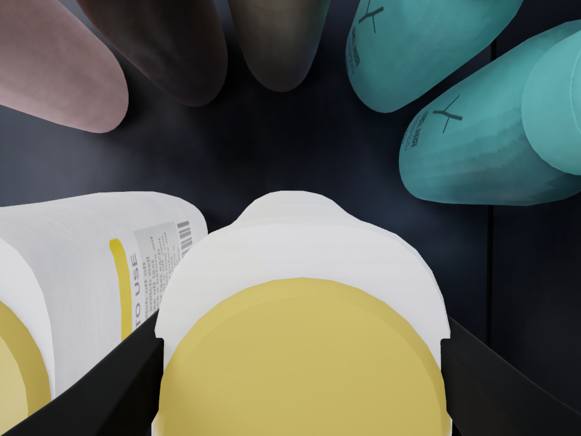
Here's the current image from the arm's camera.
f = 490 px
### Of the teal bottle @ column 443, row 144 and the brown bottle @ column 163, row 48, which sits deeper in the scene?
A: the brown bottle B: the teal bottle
B: the teal bottle

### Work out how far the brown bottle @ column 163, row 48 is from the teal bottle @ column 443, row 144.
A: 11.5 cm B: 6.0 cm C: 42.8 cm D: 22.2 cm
A: 11.5 cm

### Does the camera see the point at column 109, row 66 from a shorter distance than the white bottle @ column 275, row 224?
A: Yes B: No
B: No

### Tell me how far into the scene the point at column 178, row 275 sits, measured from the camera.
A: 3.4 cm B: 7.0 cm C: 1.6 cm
B: 7.0 cm

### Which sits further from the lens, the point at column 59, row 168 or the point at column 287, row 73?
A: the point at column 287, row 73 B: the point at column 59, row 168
B: the point at column 59, row 168

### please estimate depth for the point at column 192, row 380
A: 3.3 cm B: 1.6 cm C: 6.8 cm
C: 6.8 cm

